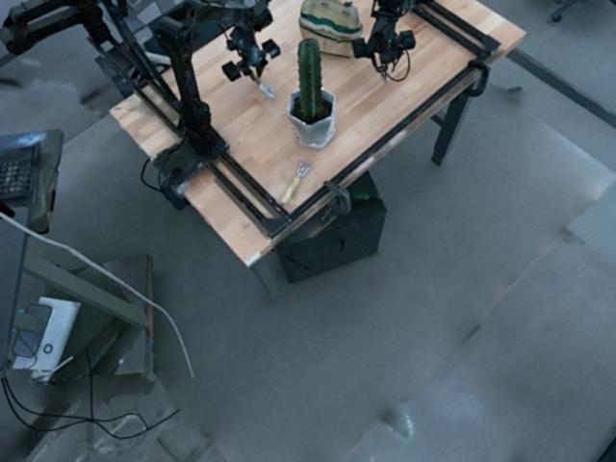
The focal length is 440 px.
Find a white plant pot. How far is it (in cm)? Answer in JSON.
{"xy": [309, 130], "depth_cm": 126.3}
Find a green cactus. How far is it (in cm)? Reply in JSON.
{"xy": [309, 96], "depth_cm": 119.6}
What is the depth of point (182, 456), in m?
1.837
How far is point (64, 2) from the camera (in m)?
1.380
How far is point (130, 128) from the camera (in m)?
1.443
